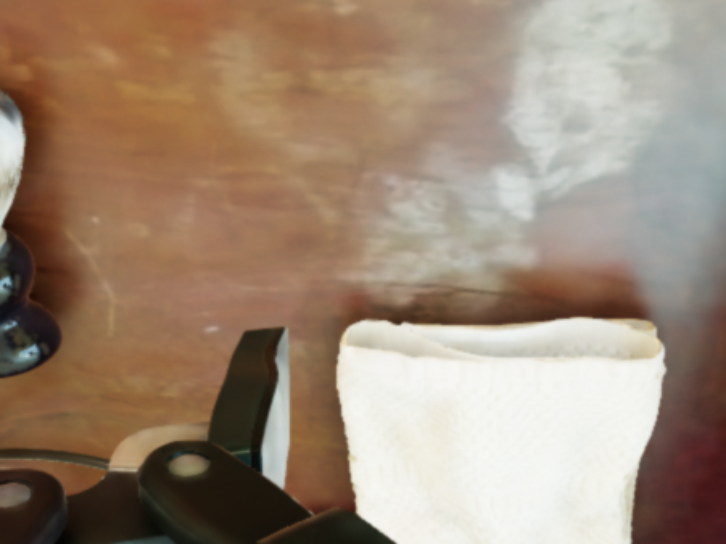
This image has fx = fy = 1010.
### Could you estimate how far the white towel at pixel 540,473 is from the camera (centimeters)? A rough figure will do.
38 cm

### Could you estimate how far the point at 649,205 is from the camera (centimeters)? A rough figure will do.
35 cm

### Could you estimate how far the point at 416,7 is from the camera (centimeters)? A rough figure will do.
32 cm

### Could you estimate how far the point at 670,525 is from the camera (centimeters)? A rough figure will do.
45 cm

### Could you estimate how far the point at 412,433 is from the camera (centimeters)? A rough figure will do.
39 cm

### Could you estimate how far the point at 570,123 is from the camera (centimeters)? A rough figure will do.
34 cm

